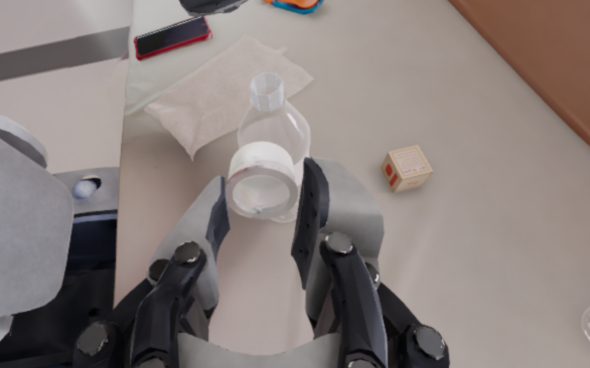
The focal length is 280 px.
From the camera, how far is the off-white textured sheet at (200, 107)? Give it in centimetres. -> 49.6cm
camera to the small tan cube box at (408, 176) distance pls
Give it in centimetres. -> 38.6cm
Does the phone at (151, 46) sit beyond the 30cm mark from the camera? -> yep
